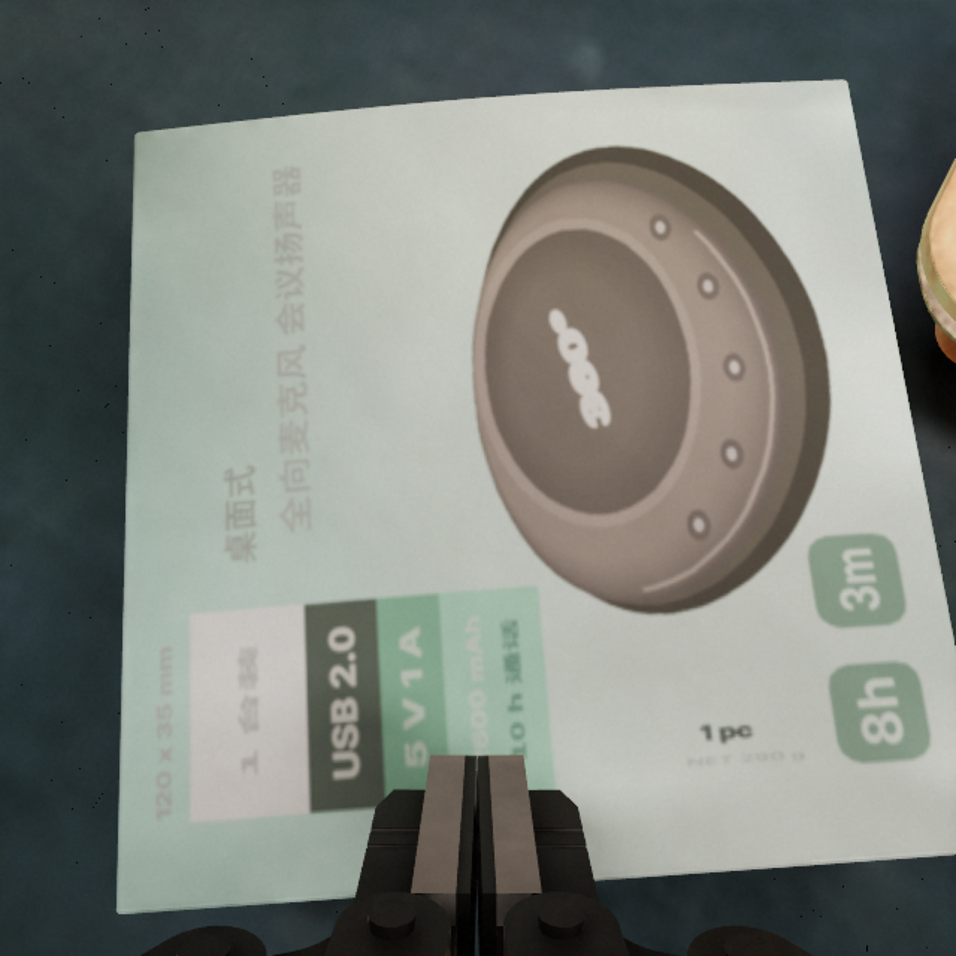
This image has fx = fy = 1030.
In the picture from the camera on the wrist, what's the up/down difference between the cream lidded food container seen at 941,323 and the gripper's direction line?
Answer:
6.6 cm up in the tool frame.
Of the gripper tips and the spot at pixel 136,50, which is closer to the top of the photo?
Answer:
The spot at pixel 136,50 is nearer the top of the photo than the gripper tips.
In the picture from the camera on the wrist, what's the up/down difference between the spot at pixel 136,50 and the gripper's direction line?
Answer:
15.3 cm up in the tool frame.
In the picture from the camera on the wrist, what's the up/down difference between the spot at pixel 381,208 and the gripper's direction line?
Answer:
9.2 cm up in the tool frame.
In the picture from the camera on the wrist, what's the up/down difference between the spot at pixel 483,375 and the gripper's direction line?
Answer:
5.8 cm up in the tool frame.
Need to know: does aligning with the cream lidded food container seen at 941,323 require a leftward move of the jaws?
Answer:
Nope
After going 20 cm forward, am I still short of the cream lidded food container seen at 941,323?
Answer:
Nope
